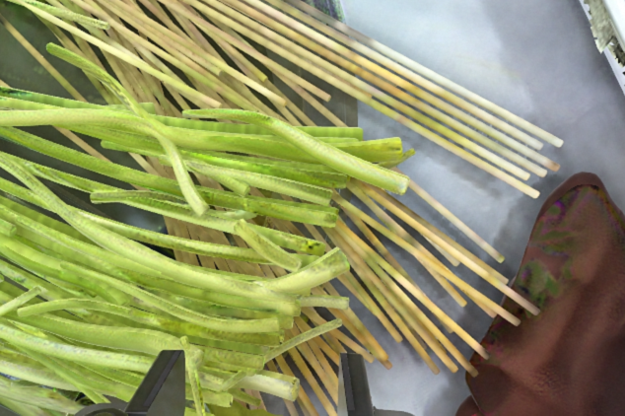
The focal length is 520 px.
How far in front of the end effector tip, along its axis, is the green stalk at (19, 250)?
Looks like 4.8 centimetres.
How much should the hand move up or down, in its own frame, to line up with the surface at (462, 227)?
It's 3.3 centimetres up in the gripper's frame.
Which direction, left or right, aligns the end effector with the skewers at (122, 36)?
Looks like left.
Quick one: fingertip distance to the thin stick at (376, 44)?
Around 15.0 centimetres, I'd say.
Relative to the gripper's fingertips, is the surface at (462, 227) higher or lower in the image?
The surface at (462, 227) is higher in the image.
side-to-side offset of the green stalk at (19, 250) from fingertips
10.2 centimetres to the left, roughly.
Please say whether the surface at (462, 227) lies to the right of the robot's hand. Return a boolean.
true
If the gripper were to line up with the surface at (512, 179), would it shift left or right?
Right, no doubt.
